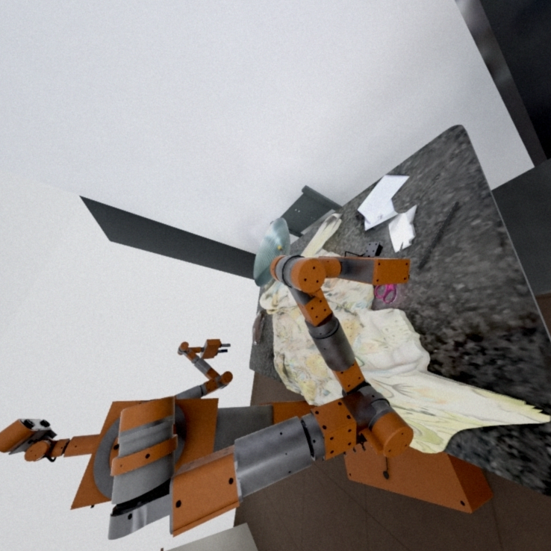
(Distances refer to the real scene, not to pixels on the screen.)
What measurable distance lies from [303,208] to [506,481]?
57.79 inches

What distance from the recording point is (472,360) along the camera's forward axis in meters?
0.359

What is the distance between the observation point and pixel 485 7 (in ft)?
1.418

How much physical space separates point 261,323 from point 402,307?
0.906 meters

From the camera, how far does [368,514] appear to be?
1080mm

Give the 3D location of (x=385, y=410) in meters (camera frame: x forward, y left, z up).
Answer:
(0.313, -0.195, -0.232)

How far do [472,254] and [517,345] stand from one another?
19.2 cm

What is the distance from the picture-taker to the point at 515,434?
0.966 ft

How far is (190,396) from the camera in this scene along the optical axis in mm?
922

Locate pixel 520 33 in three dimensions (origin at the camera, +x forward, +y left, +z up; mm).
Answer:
(459, -646, 633)

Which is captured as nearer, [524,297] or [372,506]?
[524,297]

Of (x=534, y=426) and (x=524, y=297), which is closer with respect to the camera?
(x=534, y=426)

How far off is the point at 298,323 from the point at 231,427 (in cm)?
44.3

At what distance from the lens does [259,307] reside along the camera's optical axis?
140.4 cm

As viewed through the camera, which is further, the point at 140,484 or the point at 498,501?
the point at 498,501

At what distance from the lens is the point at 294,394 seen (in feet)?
6.332

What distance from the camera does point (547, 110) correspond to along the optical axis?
0.583 m
